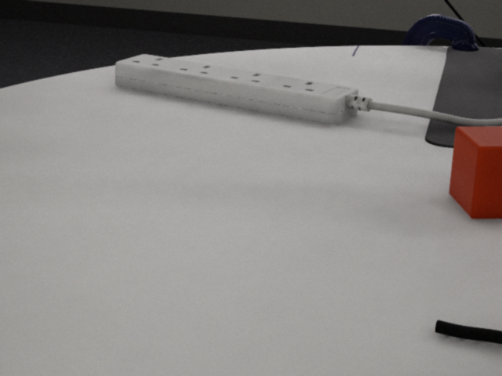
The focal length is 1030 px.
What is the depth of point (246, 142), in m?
0.83
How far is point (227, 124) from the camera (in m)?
0.88
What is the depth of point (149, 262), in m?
0.59
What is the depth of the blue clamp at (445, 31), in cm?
123.6
